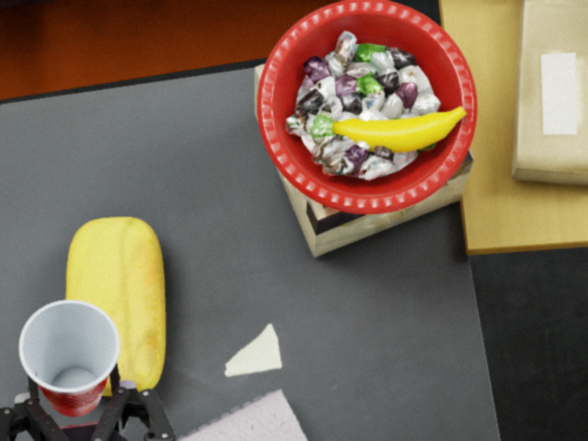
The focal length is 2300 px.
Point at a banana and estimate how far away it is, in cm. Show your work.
Position in the image: (432, 131)
Edge pixels: (398, 119), (402, 152)
Span in pixels = √((402 − 398)² + (152 − 119)²) = 33 px
Physical span ≈ 2.6 cm
Distance from the camera = focal length × physical span / span in pixels = 2300 × 2.6 / 33 = 181.2 cm
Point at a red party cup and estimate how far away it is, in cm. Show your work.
Position in the image: (78, 370)
Edge pixels: (46, 397), (88, 303)
Span in pixels = √((88 − 46)² + (397 − 303)²) = 103 px
Physical span ≈ 8.0 cm
Distance from the camera = focal length × physical span / span in pixels = 2300 × 8.0 / 103 = 178.6 cm
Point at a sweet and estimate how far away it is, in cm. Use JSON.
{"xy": [335, 108], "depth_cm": 184.5}
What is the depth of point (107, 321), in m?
1.75
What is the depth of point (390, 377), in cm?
197.0
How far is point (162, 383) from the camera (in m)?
1.97
